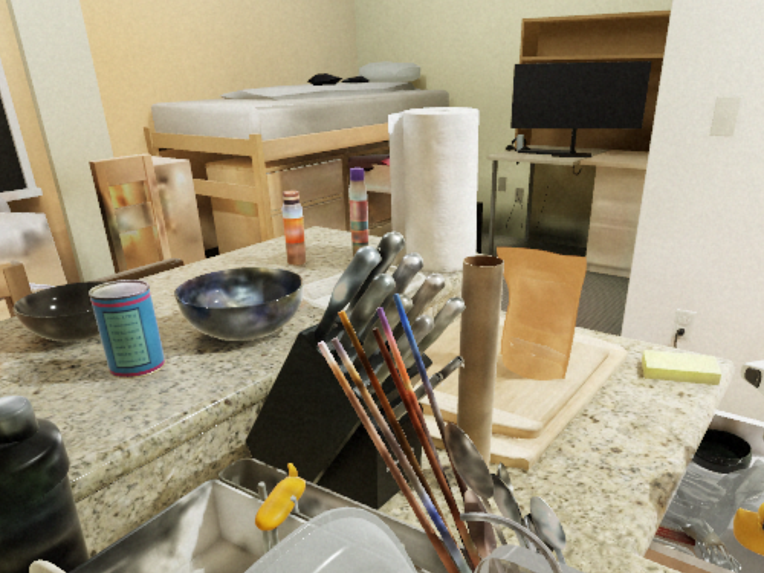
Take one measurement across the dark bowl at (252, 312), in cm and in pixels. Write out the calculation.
True size ≈ 17.1 cm
Edges: (177, 304), (301, 304)
Apparent size = 301 - 177 = 124 px
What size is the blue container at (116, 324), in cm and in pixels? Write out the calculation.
True size ≈ 13.0 cm
Edges: (117, 281), (137, 377)
Apparent size = √((137 - 117)² + (377 - 281)²) = 98 px
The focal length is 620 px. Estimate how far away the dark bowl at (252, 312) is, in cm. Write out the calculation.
Depth = focal length × true size / apparent size = 620 × 17.1 / 124 = 85.5 cm
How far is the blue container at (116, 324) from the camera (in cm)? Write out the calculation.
Depth = focal length × true size / apparent size = 620 × 13.0 / 98 = 82.2 cm
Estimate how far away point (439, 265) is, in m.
1.155
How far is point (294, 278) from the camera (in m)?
0.964
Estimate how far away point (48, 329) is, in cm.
86.6
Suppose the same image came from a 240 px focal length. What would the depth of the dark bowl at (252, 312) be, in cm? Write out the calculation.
Depth = focal length × true size / apparent size = 240 × 17.1 / 124 = 33.1 cm
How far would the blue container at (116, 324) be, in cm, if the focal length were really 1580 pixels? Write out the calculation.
Depth = focal length × true size / apparent size = 1580 × 13.0 / 98 = 209.6 cm
